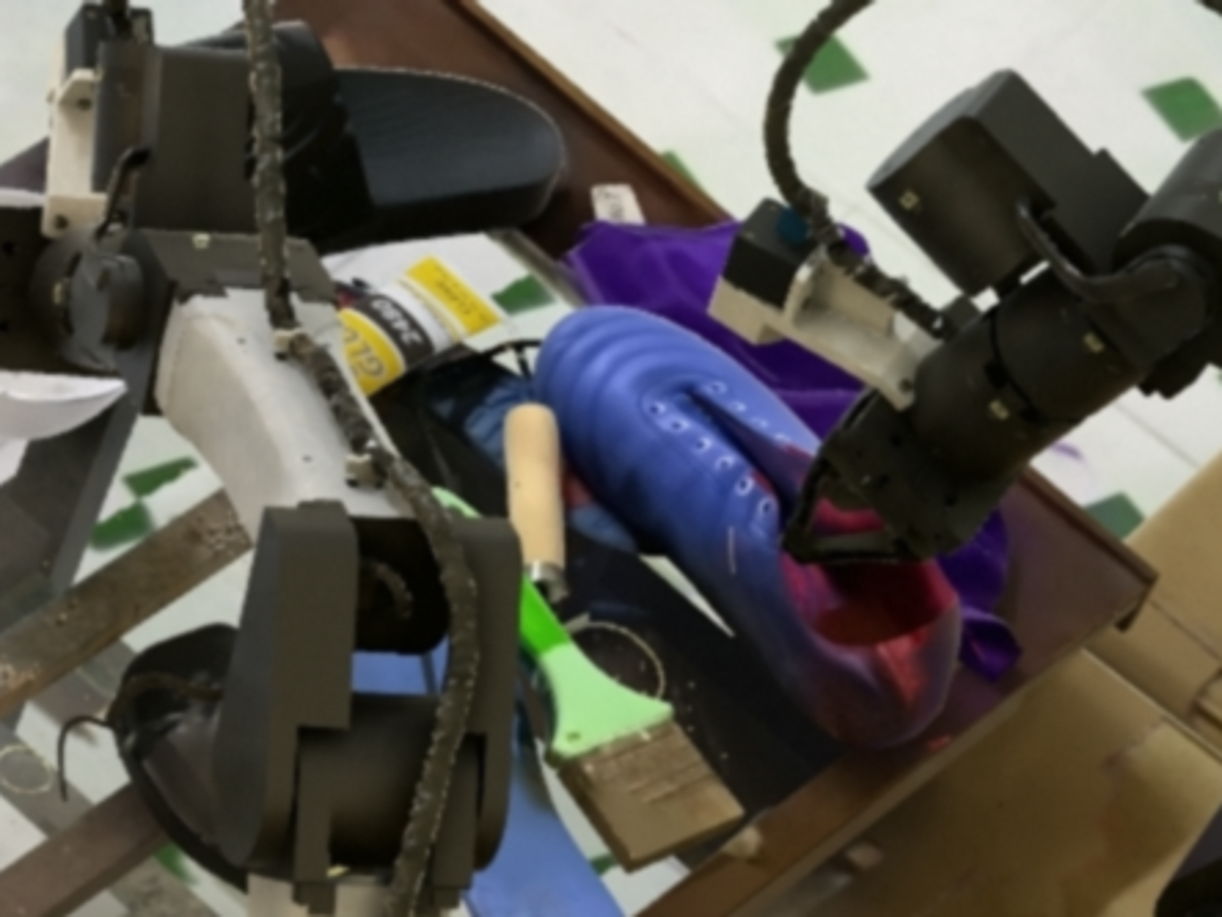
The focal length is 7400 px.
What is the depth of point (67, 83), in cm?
291.5
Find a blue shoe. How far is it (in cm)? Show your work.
Location: (744, 469)
Edge pixels: (561, 317), (939, 710)
Span in pixels = sqrt((939 - 561)^2 + (710 - 317)^2) = 545 px
Real span: about 24.2 cm
Distance = focal length * real span / span in pixels = 7400 * 24.2 / 545 = 328.6 cm
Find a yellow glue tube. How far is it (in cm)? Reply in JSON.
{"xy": [422, 293], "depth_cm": 316.9}
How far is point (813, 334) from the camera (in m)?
2.870
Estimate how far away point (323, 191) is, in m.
3.173
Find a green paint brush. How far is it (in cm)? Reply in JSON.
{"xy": [606, 742], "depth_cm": 304.3}
